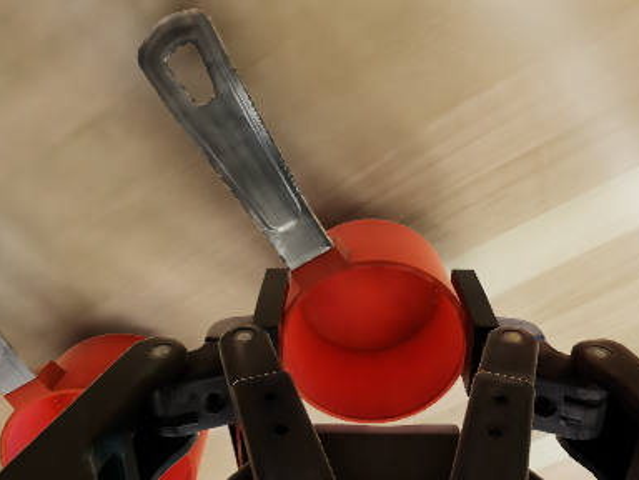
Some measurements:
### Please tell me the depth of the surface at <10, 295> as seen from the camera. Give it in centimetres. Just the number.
18.9

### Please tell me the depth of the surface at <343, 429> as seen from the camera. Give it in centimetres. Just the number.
11.1

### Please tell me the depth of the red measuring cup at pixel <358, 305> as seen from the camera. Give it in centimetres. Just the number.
18.7

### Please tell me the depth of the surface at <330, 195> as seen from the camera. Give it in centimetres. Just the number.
17.7

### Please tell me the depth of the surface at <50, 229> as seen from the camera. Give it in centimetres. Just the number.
17.5

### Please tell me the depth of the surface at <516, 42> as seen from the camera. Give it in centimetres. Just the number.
15.3

